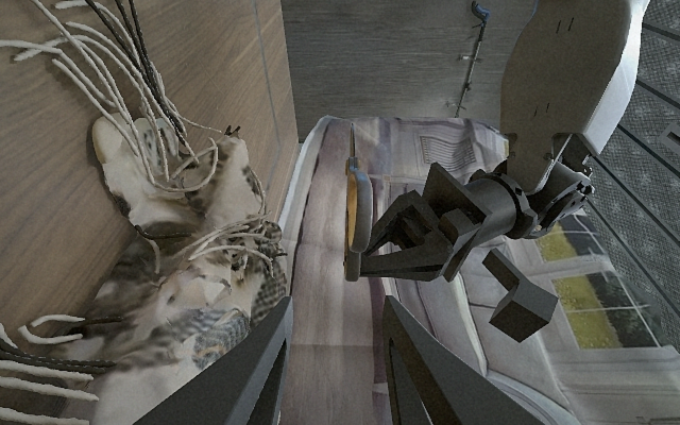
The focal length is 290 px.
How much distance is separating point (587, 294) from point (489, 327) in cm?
23.6

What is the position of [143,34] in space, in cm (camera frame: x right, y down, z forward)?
(-16.6, -15.1, 24.6)

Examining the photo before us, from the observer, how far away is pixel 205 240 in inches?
8.79

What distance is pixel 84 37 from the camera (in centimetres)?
18.5

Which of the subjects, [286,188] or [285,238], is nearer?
[285,238]

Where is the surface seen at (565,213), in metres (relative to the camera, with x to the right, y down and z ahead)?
(0.212, 0.001, 0.272)

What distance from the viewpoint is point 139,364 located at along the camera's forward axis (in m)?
0.14

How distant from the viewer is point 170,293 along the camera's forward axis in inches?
7.16

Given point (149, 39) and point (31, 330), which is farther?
point (149, 39)

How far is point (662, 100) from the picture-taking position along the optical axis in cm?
129.4

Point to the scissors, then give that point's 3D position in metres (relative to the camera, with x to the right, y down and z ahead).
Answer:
(353, 218), at (0.010, 0.004, 0.210)

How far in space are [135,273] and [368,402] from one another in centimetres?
42.6

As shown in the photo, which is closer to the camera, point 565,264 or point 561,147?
point 561,147

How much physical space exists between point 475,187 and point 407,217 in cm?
7.1

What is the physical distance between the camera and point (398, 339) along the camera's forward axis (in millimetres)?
87

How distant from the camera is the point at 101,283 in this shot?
210 millimetres

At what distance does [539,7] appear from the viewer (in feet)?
0.93

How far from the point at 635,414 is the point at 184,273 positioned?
0.78 metres
